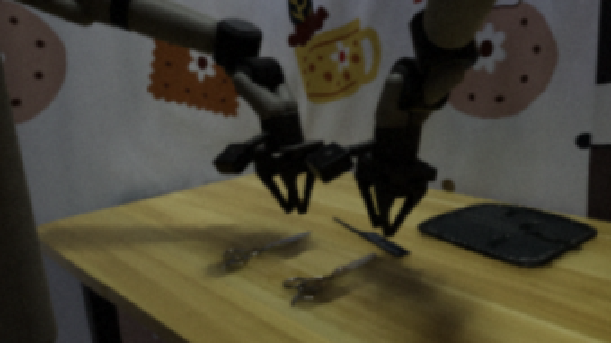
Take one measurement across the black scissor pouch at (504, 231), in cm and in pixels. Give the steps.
Real size ≈ 22.1 cm
Opposite edges: (435, 216), (578, 249)
Size in pixels = √((578 - 435)² + (249 - 216)²) = 147 px
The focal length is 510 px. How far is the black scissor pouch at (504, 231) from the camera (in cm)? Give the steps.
Distance = focal length · real size / size in pixels = 510 · 22.1 / 147 = 76.7 cm
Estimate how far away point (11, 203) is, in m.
0.34
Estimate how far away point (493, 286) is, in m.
0.61
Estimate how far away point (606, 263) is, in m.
0.66
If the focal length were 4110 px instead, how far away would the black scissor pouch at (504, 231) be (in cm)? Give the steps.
Distance = focal length · real size / size in pixels = 4110 · 22.1 / 147 = 617.9 cm
